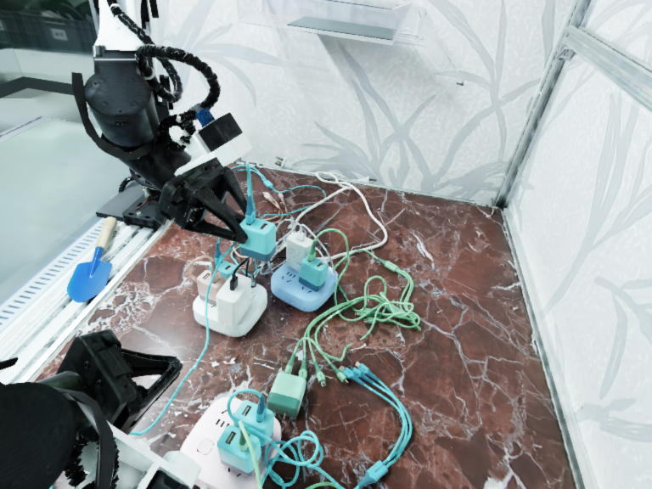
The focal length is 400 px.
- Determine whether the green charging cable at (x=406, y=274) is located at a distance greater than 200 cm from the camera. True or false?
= False.
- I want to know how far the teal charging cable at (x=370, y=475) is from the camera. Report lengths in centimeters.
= 46.7
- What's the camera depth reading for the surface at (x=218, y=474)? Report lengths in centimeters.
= 43.6
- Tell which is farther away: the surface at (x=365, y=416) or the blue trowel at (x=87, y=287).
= blue trowel at (x=87, y=287)
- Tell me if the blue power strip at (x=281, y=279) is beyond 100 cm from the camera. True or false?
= False.
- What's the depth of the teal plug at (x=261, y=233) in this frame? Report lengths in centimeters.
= 47.8
